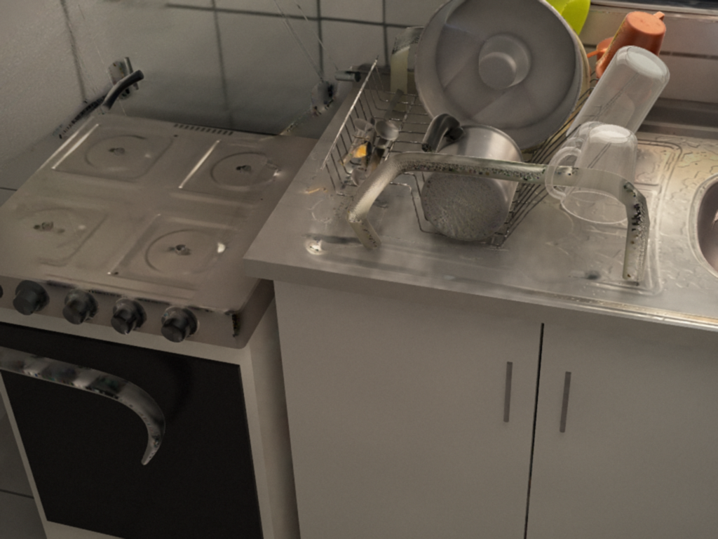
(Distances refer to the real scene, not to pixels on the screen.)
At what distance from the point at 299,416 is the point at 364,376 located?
15.3 cm

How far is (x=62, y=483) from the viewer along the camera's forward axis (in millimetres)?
1955

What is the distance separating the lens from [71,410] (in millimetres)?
1822

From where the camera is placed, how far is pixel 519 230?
1.53 meters

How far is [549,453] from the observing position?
158.5 cm

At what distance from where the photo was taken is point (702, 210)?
159.4 centimetres

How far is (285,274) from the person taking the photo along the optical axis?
1485 mm

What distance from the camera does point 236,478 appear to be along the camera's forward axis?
179.9 centimetres

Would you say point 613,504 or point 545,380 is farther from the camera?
point 613,504

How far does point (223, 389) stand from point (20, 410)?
16.27 inches

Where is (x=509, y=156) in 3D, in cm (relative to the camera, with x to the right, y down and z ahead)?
(20.2, -15.1, 147.3)

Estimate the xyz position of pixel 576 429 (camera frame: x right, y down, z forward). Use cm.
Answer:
(30.6, 22.4, 154.1)

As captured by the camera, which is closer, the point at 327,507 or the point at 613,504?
the point at 613,504

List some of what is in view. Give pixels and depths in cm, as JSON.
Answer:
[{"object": "drinking glass", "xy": [625, 78], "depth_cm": 142.8}, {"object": "dish rack", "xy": [526, 174], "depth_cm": 137.1}, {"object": "clear mug", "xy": [592, 194], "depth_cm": 134.3}, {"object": "cutlery", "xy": [386, 128], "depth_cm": 159.9}]

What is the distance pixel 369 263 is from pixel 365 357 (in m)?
0.17

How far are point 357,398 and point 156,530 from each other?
0.56 metres

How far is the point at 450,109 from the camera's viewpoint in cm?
161.5

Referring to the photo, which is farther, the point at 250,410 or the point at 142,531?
the point at 142,531
